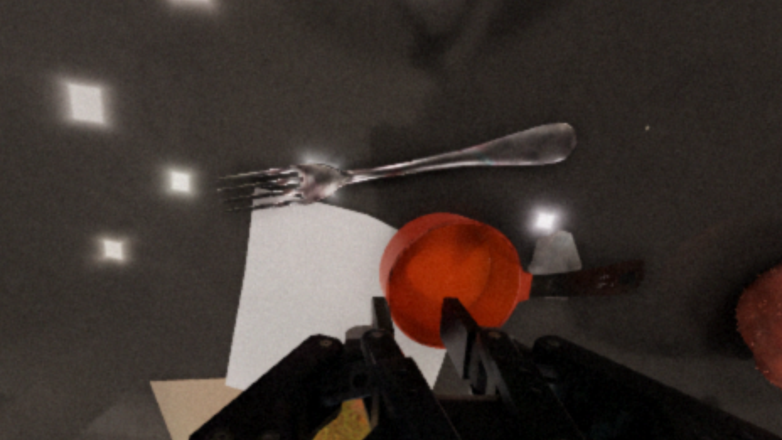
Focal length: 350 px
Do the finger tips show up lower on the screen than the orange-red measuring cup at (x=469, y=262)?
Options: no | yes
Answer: yes
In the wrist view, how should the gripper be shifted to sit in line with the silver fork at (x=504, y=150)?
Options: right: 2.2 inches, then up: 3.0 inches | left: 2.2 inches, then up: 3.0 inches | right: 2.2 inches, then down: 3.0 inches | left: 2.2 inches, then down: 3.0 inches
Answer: right: 2.2 inches, then up: 3.0 inches
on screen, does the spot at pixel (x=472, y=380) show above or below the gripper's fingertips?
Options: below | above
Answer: below
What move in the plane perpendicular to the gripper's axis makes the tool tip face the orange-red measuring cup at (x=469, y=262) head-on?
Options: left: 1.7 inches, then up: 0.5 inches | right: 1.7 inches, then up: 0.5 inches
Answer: right: 1.7 inches, then up: 0.5 inches
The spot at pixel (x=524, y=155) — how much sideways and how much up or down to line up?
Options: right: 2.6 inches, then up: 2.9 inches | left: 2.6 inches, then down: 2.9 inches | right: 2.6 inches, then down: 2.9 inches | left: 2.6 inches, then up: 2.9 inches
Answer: right: 2.6 inches, then up: 2.9 inches
